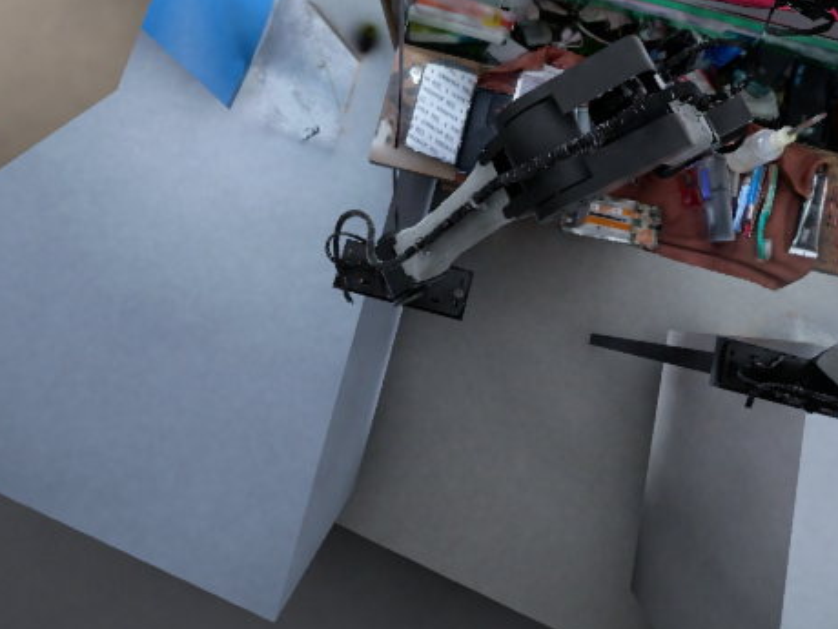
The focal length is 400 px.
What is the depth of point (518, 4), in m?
0.680
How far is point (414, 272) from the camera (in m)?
0.463
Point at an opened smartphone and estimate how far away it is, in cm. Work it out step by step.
Position in the image: (598, 216)
Edge pixels: (607, 240), (616, 197)
Apparent span = sqrt((616 - 607)^2 + (240 - 197)^2) = 44 px
True span: about 7.4 cm
Distance = focal length * true span / apparent span = 400 * 7.4 / 44 = 67.3 cm
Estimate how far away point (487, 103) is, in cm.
67.4
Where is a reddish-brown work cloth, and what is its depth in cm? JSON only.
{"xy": [680, 232], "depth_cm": 66.2}
